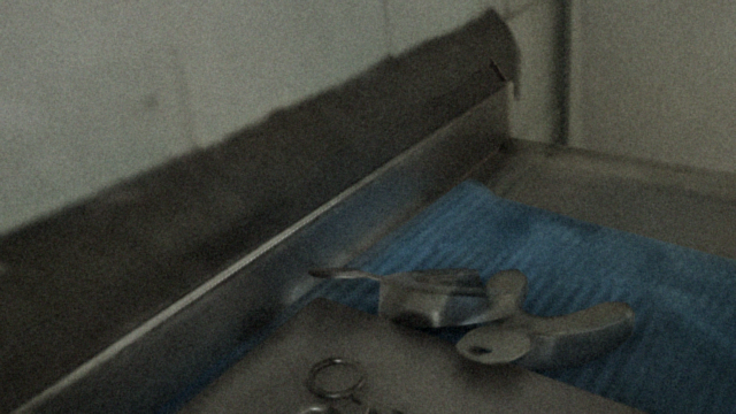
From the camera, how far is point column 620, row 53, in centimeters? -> Point column 620, row 53 sits about 61.1cm away.
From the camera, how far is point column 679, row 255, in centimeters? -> Point column 679, row 255 sits about 39.5cm away.
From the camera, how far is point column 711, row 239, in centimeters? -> Point column 711, row 239 sits about 41.3cm away.
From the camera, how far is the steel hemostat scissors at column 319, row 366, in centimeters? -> The steel hemostat scissors at column 319, row 366 sits about 30.2cm away.
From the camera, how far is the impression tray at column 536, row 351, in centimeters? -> The impression tray at column 536, row 351 sits about 31.8cm away.
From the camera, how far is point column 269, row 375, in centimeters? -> Point column 269, row 375 sits about 30.2cm away.
